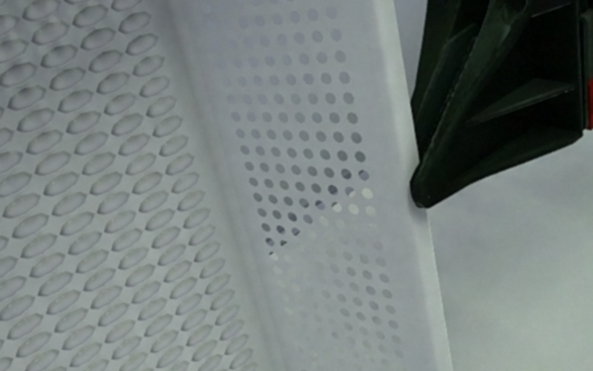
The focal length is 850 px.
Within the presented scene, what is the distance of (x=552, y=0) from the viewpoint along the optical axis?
1.028ft

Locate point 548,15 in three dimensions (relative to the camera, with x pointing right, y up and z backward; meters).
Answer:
(0.098, 0.066, -0.327)

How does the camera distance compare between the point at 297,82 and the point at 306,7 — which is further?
the point at 297,82

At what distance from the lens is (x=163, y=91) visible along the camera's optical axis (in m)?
0.341

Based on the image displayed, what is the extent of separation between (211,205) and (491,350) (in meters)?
0.217

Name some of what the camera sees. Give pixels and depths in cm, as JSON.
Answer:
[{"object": "white plastic basket", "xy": [63, 321], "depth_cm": 33.3}]

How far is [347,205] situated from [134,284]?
0.094 m

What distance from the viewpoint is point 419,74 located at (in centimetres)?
33.2

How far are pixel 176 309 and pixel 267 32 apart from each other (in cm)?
13.2

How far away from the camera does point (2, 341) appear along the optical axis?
0.318 metres

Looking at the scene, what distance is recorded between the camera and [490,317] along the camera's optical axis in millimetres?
519

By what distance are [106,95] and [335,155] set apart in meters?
0.090

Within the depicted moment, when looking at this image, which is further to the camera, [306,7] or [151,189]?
[151,189]

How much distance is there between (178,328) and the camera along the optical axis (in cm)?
37.5

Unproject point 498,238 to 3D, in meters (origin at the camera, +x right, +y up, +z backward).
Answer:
(0.139, -0.036, -0.579)

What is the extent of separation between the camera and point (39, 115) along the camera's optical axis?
306mm

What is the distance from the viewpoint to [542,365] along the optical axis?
1.590 ft
